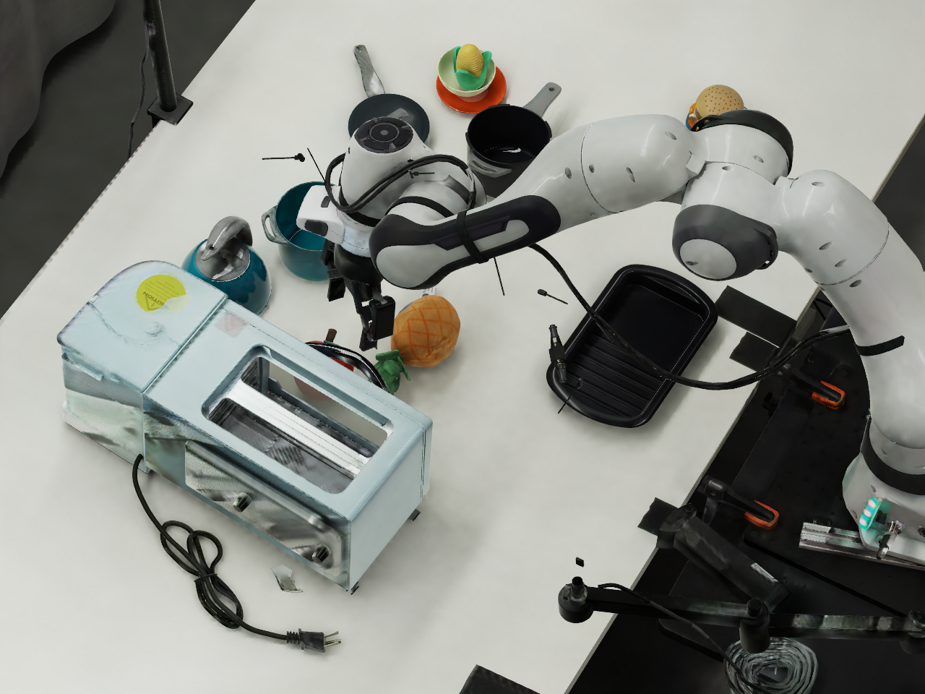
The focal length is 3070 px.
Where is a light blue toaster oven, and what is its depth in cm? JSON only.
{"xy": [246, 378], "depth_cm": 390.2}
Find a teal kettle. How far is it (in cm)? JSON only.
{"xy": [254, 281], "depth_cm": 406.9}
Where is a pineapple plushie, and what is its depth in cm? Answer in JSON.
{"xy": [430, 322], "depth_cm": 401.9}
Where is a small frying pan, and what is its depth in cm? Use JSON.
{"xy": [371, 78], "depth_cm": 429.7}
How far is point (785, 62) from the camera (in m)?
4.368
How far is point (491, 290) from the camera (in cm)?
414.0
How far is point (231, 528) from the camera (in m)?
3.930
